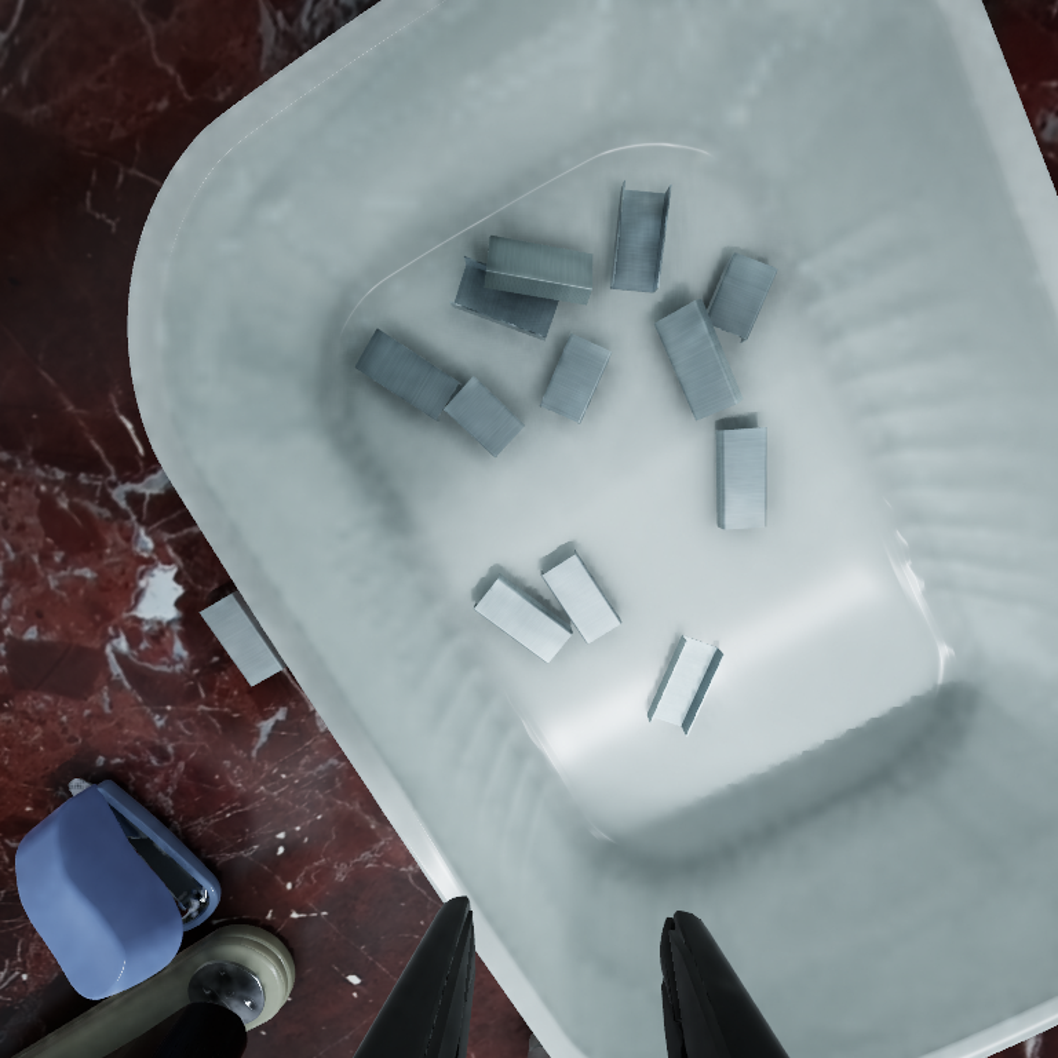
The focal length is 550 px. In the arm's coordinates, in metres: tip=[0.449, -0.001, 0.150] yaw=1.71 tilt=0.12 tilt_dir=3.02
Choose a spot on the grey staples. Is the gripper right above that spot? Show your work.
Grey staples: at (681, 701)
Going straight down, the gripper lands at: (550, 678)
Error right in the picture ≈ 0.042 m
Error up in the picture ≈ -0.008 m
Picture right, in the arm's axes = (cos(yaw), sin(yaw)) = (cos(1.71), sin(1.71)) = (-0.139, 0.990)
Picture up, in the arm's axes = (-sin(yaw), cos(yaw)) = (-0.990, -0.139)
Move = error right · picture right + error up · picture up = 0.042 · (-0.139, 0.990) + (-0.008) · (-0.990, -0.139) = (0.002, 0.043) m
Target = tip + move = (0.449, -0.001) + (0.002, 0.043) = (0.451, 0.042) m
Length of the move = √(0.002² + 0.043²) = 0.043 m
Lined up (within 0.02 m)? 0.043 ≥ 0.02, so no
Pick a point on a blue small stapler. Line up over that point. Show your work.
Blue small stapler: at (98, 850)
Going straight down, the gripper lands at: (550, 678)
Error right in the picture ≈ -0.143 m
Error up in the picture ≈ -0.049 m
Picture right, in the arm's axes = (cos(yaw), sin(yaw)) = (cos(1.71), sin(1.71)) = (-0.139, 0.990)
Picture up, in the arm's axes = (-sin(yaw), cos(yaw)) = (-0.990, -0.139)
Move = error right · picture right + error up · picture up = -0.143 · (-0.139, 0.990) + (-0.049) · (-0.990, -0.139) = (0.068, -0.135) m
Target = tip + move = (0.449, -0.001) + (0.068, -0.135) = (0.517, -0.136) m
Length of the move = √(0.068² + (-0.135)²) = 0.151 m
Lined up before moving (within 0.02 m)? 0.151 ≥ 0.02, so no
